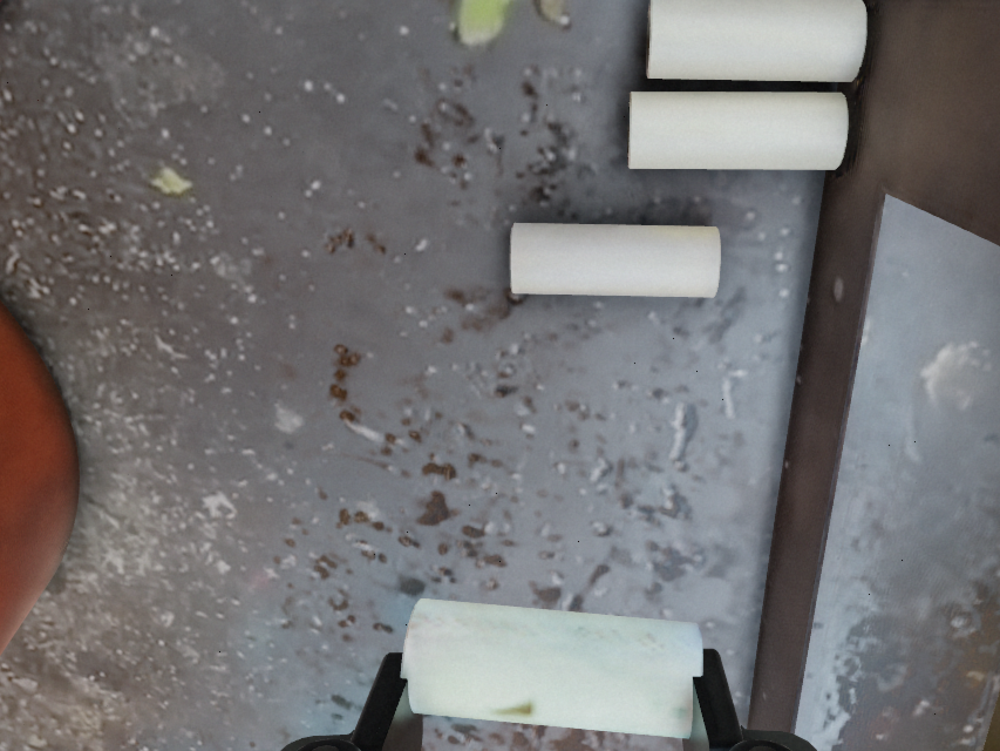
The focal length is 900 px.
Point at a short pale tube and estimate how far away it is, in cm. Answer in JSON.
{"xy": [590, 249], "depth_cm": 27.4}
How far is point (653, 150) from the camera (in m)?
0.26
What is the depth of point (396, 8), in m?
0.27
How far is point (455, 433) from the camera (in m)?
0.32
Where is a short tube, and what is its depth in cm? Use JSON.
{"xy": [646, 656], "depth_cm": 17.3}
